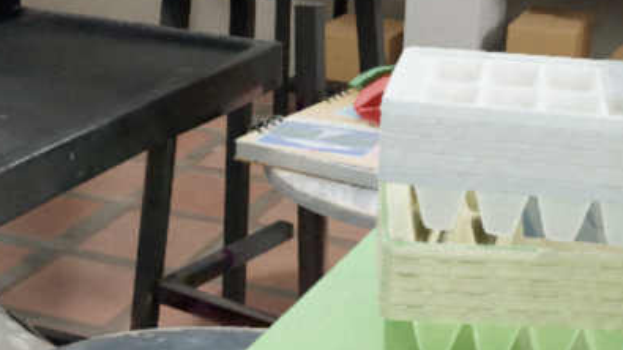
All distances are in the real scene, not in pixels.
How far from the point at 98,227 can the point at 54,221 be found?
98 millimetres

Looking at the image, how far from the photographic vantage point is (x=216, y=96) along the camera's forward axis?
1286 mm

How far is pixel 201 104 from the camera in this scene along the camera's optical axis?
4.125ft

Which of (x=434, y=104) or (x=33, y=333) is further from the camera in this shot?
(x=33, y=333)

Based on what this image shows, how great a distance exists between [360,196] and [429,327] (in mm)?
347

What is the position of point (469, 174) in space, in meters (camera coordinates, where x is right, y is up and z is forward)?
(0.067, 0.000, 0.538)

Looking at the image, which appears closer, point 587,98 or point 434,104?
point 434,104

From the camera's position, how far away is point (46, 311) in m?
2.201

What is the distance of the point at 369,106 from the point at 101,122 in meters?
0.237

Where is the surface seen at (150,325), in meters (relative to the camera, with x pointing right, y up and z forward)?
(-0.225, -0.211, 1.777)

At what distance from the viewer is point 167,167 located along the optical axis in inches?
68.22

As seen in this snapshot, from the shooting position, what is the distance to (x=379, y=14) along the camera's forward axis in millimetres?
1740

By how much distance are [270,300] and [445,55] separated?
1681mm

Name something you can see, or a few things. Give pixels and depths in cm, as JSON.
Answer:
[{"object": "white ice tray", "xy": [497, 101], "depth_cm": 57.3}]

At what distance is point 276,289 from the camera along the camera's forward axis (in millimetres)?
2318

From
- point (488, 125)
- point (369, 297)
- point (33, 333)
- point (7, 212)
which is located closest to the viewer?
point (488, 125)

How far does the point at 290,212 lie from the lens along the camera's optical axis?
8.838ft

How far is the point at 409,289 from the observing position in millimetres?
557
